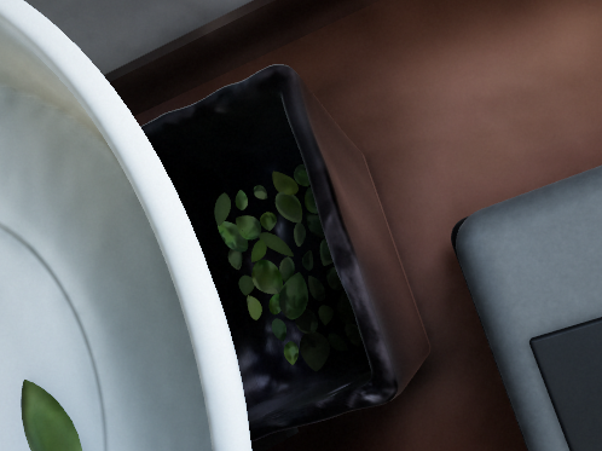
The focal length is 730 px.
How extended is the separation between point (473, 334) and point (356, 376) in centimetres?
23.8

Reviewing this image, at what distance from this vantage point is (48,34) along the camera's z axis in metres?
0.16

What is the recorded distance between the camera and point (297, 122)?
652 millimetres

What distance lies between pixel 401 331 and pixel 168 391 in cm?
54.7

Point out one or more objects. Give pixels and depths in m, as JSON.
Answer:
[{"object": "fallen leaf", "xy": [266, 283], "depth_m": 0.796}, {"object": "black trash bin", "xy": [272, 126], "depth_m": 0.754}]

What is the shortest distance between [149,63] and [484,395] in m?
0.60

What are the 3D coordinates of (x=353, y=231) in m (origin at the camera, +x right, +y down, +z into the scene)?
(0.047, 0.006, 0.663)

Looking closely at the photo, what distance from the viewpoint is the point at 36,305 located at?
8.79 inches

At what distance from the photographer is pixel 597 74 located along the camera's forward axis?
894mm

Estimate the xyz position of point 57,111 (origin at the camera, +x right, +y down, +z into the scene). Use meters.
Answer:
(-0.075, -0.035, 0.220)

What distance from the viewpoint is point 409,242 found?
943 mm

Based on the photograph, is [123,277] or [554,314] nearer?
[123,277]

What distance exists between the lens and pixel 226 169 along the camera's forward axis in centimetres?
81.7

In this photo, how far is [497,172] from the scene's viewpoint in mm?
918

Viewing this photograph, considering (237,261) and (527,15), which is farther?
(527,15)

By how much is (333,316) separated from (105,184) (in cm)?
57.8

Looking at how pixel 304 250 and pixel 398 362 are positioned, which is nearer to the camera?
pixel 398 362

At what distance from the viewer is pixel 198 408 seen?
0.630 feet
